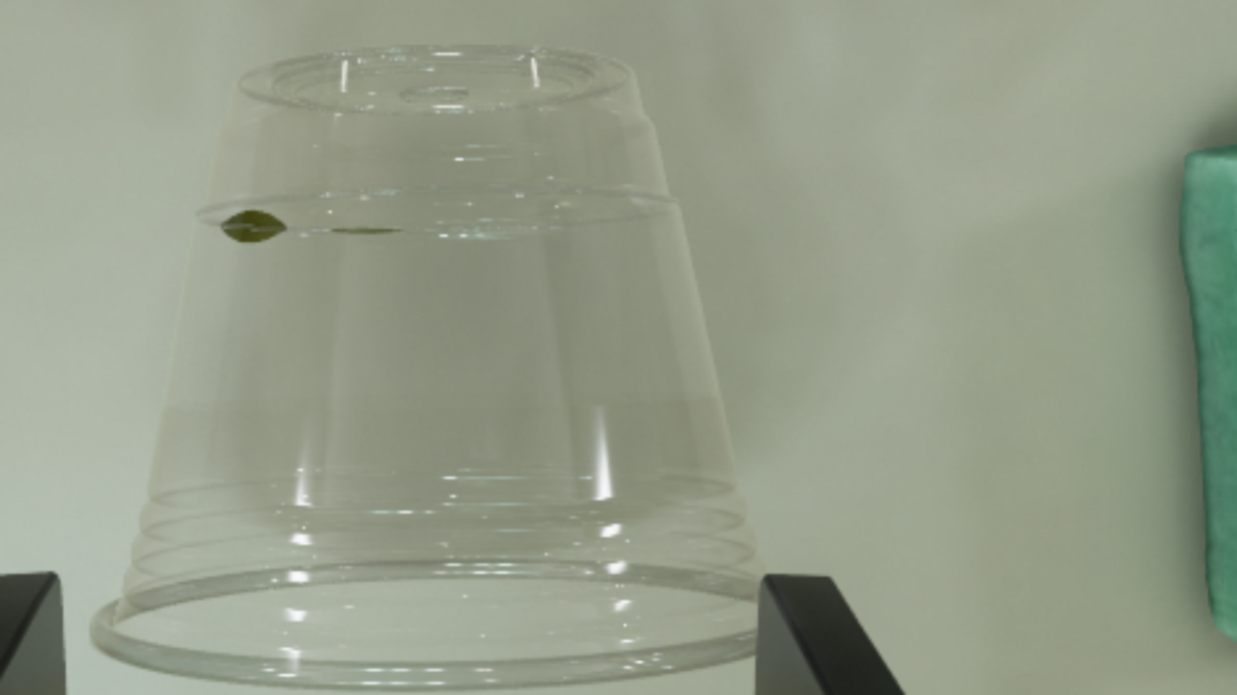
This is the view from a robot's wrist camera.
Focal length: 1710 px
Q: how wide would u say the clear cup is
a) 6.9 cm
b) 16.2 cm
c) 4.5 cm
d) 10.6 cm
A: a) 6.9 cm
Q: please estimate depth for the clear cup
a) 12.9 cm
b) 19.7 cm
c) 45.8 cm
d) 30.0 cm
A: b) 19.7 cm
